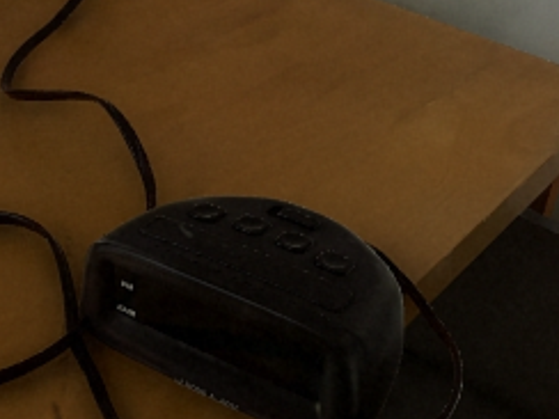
(1) distance from camera to the black digital clock at [276, 333]?
Solution: Looks like 0.216 m.
(2) In this image, which is closer: the spot at [335, 262] or the spot at [360, 3]?
Solution: The spot at [335, 262] is nearer.
(3) Where along the depth axis is the spot at [374, 351], counting from the camera?
Solution: Somewhere near 0.212 m.
(4) When you look at this photo, can you tell me which of the two, the spot at [484, 323] or the spot at [415, 115], is positioned farther away from the camera that took it?
Solution: The spot at [484, 323].
(5) What's the z-distance of the spot at [356, 10] from the camera?
Solution: 0.489 m from the camera.
(6) Estimate the distance that separates the spot at [484, 323] and the spot at [335, 262].
Solution: It comes to 0.307 m.
